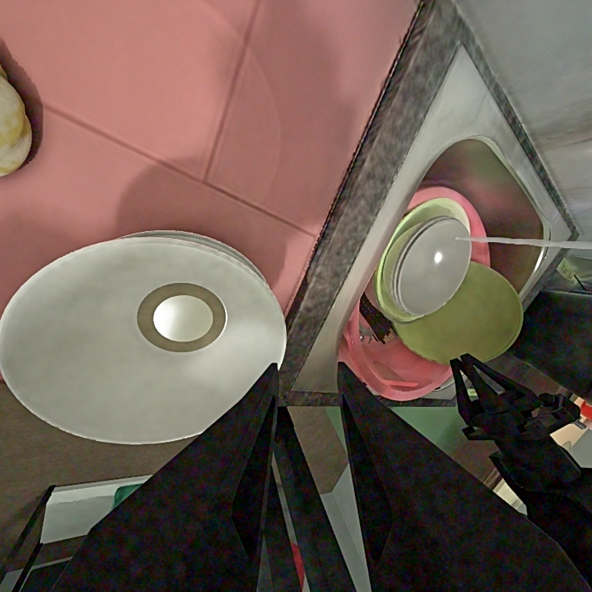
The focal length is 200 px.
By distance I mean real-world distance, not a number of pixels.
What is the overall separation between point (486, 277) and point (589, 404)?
31.7cm

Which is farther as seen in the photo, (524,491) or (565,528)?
(524,491)

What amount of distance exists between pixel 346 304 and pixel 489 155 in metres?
0.249

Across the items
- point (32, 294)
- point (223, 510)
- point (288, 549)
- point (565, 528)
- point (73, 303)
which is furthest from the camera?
point (288, 549)

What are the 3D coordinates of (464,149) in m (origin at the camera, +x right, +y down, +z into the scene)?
(0.206, -0.179, 0.249)

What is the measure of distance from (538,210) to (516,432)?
1.030 ft

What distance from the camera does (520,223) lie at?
351 mm

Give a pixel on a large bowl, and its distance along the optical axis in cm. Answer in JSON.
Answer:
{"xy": [371, 294], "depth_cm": 34.5}

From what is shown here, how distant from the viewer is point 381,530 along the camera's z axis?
0.065m

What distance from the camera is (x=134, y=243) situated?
8.9cm

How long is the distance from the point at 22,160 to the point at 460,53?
0.336m

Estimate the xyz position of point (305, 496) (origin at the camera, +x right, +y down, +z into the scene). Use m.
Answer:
(0.021, 0.443, 0.450)

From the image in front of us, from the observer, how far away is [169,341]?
0.519ft

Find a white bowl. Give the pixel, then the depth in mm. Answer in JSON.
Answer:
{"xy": [208, 314], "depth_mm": 161}

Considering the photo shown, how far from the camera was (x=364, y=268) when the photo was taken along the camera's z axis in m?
0.227

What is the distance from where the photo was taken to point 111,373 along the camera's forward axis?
135mm

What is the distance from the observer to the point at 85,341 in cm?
12.3

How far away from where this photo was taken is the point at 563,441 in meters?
0.825

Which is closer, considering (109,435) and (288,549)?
(109,435)
